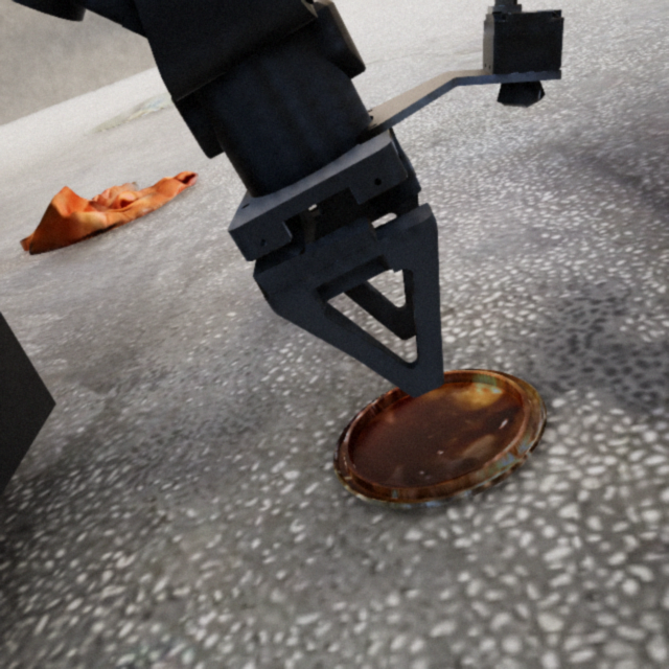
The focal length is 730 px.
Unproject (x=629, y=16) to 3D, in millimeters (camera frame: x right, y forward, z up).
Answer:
(451, 1122, 486)

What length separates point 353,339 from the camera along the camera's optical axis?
28.4 cm

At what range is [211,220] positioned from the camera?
91.7 centimetres

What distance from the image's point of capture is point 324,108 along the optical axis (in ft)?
0.867

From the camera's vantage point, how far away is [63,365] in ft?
2.094

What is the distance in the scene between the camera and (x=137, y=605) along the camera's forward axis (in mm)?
330

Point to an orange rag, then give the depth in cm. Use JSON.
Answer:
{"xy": [64, 229], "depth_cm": 104.8}

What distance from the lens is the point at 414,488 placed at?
1.061 ft

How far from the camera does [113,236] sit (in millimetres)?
1019

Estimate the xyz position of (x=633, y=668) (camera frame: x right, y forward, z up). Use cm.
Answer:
(9.2, 22.5, -10.2)

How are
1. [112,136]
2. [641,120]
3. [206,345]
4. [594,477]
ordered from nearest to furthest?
1. [594,477]
2. [206,345]
3. [641,120]
4. [112,136]

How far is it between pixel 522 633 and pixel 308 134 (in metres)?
0.189

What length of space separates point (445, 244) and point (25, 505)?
0.356 meters

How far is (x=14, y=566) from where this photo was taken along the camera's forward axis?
39.3 centimetres

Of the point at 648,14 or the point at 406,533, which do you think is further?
the point at 648,14

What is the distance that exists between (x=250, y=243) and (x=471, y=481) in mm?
145

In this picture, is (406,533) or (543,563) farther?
(406,533)

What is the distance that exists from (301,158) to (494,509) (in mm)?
162

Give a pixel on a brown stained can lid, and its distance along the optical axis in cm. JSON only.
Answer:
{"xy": [452, 450], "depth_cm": 34.8}
